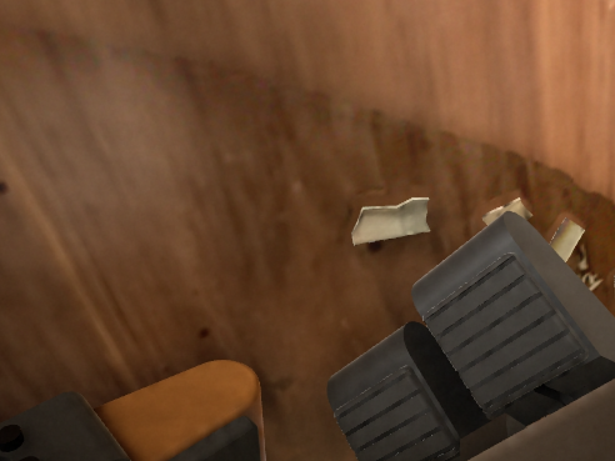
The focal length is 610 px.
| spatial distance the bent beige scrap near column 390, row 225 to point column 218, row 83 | 4.8 cm. |
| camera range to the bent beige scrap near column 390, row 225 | 12.9 cm. |
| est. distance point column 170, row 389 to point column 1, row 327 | 3.1 cm. |
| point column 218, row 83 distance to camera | 10.4 cm. |
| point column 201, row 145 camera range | 10.8 cm. |
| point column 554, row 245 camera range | 15.1 cm. |
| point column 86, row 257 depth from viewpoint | 10.7 cm. |
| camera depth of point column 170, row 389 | 11.3 cm. |
